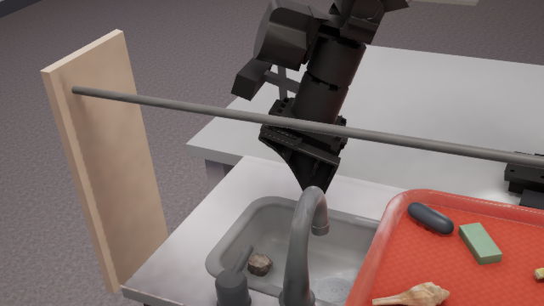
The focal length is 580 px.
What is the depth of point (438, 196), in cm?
81.7
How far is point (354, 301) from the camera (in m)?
0.661
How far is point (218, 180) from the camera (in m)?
1.065
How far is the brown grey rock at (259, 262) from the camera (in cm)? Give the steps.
Actual size: about 3.0 cm
Endpoints: (254, 274), (264, 255)
Size in pixels = sqrt((264 - 254)^2 + (274 - 255)^2) = 21 px
Depth = focal length * actual size / size in pixels = 580 * 3.0 / 21 = 82.9 cm
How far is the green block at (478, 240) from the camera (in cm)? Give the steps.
Actual size: about 6.2 cm
Endpoints: (467, 224), (493, 263)
Size in pixels = sqrt((493 - 467)^2 + (263 - 224)^2) = 47 px
Depth = focal length * actual size / size in pixels = 580 * 6.2 / 47 = 76.5 cm
